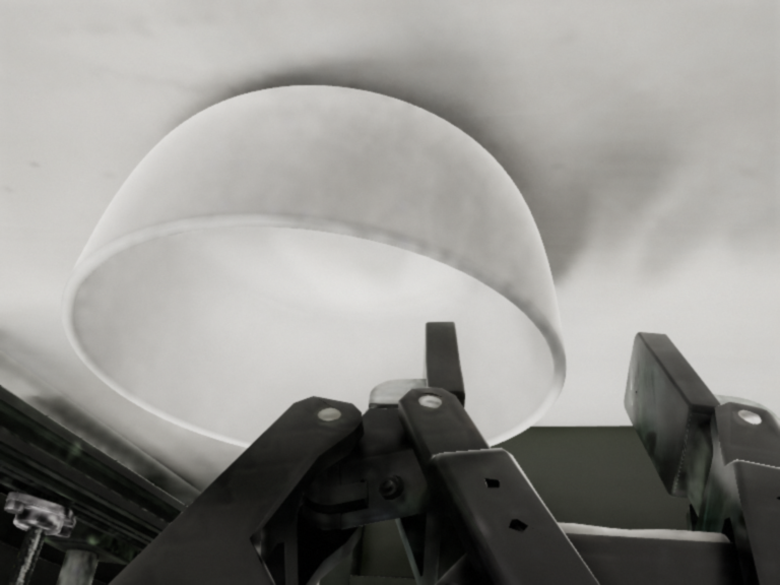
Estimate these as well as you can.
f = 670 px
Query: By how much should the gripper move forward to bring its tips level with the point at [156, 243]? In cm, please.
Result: roughly 2.0 centimetres
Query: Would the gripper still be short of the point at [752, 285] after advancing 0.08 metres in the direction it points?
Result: no
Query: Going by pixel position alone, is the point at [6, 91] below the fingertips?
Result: no
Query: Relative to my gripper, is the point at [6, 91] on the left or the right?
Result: left
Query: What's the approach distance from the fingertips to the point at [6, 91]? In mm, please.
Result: roughly 7 millimetres
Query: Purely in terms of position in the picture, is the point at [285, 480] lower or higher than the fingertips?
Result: lower
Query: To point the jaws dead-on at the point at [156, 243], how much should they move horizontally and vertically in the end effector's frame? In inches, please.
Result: left by 4.1 inches, then up by 0.9 inches
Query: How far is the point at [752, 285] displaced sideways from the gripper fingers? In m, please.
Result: right by 0.068 metres
